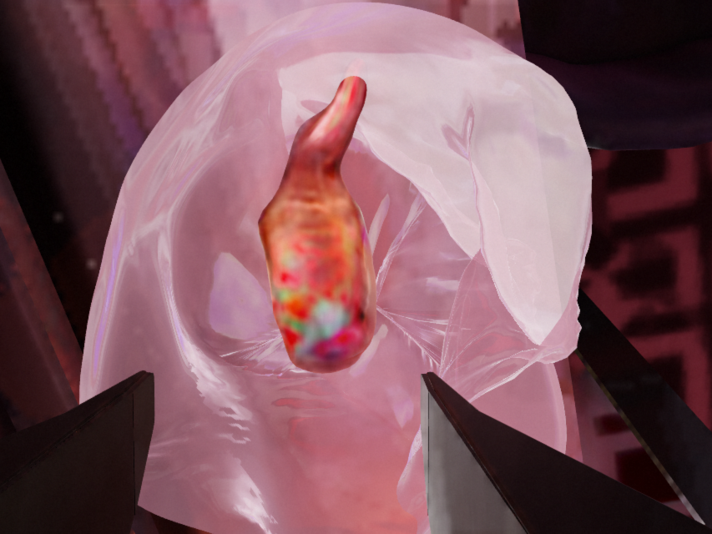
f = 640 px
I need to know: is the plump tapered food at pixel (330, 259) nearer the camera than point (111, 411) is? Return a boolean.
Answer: false
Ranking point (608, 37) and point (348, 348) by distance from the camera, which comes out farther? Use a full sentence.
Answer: Comparing how far point (608, 37) and point (348, 348) are from the camera, the farther is point (608, 37).
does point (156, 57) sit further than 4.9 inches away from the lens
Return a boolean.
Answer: true
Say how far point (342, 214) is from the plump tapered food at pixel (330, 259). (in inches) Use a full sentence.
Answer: The distance separating point (342, 214) and the plump tapered food at pixel (330, 259) is roughly 0.8 inches.
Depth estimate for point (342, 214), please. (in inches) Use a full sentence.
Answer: The distance between the camera and point (342, 214) comes out to 10.8 inches.
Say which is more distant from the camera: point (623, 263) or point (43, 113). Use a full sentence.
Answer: Of the pair point (623, 263) and point (43, 113), the one farther out is point (623, 263).
